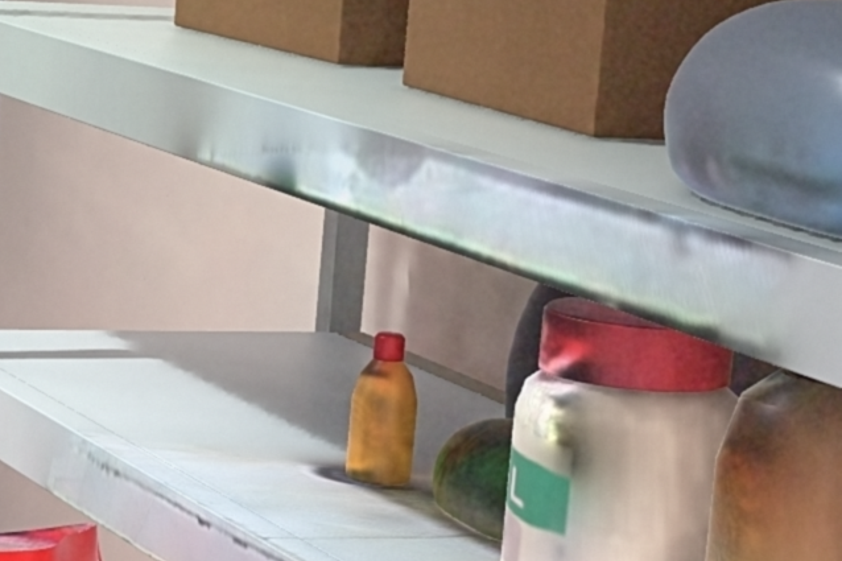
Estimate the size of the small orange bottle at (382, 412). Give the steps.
True size ~ 12.0 cm
Endpoints: (377, 485), (387, 361)
Size in pixels = sqrt((387 - 377)**2 + (485 - 361)**2) = 124 px
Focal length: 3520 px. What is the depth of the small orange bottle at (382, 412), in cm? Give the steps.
Depth = focal length * true size / size in pixels = 3520 * 12.0 / 124 = 340.6 cm
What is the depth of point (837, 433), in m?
2.378
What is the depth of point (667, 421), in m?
2.696
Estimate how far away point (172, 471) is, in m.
3.414
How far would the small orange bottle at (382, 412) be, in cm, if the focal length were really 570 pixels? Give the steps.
Depth = focal length * true size / size in pixels = 570 * 12.0 / 124 = 55.2 cm
